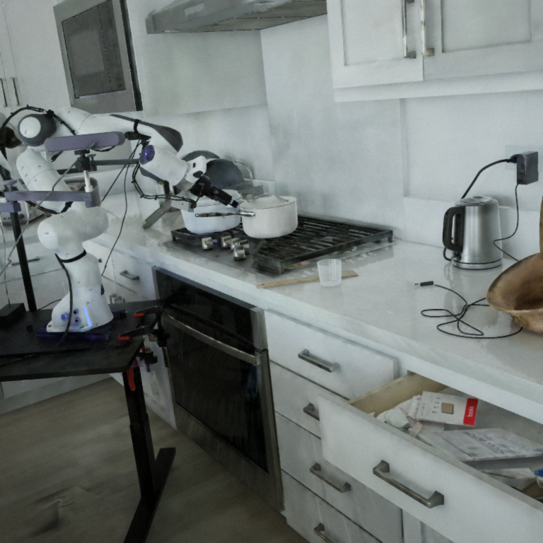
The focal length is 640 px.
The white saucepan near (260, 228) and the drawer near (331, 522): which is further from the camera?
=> the white saucepan
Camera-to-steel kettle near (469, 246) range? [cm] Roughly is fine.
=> 179 centimetres
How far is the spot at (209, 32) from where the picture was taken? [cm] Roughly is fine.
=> 248 centimetres
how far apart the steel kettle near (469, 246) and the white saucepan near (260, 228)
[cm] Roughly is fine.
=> 72 centimetres
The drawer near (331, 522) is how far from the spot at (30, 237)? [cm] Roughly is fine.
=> 211 centimetres
